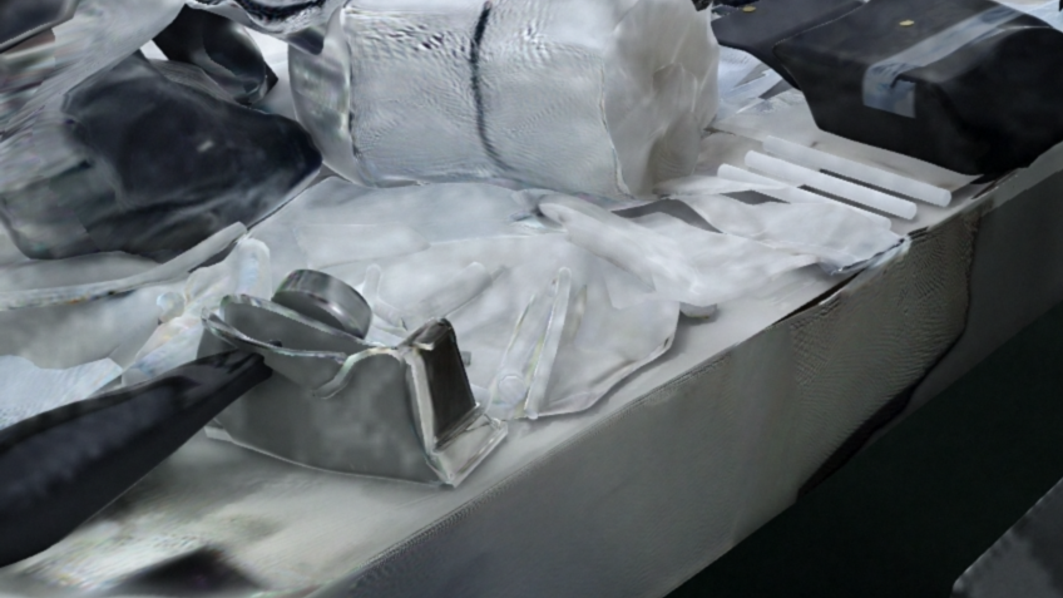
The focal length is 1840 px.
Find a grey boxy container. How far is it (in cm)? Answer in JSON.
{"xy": [418, 384], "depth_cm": 127.7}
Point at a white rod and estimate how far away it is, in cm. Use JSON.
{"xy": [795, 154], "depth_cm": 174.2}
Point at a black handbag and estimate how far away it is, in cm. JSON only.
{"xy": [1012, 104], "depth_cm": 170.8}
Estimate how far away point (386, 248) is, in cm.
157.7
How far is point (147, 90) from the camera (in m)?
1.61
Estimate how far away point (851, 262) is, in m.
1.55
